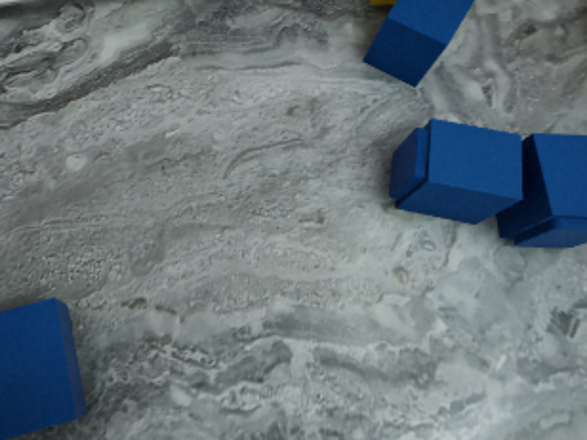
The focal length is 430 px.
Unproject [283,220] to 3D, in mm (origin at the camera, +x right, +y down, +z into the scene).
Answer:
(-10, 0, 218)

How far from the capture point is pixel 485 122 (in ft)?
0.866

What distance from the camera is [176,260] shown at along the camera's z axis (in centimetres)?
19.8

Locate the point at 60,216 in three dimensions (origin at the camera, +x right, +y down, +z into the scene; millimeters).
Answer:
(-118, -2, 191)

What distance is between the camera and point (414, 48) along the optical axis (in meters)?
0.241

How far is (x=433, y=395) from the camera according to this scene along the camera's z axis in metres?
0.206

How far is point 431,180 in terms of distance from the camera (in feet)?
0.670

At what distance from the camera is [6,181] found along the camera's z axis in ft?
0.624

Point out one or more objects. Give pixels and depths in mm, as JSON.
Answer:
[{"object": "blue toy brick", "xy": [31, 366], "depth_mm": 145}]

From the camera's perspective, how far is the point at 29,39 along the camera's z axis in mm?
221

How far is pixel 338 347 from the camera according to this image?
0.203 m
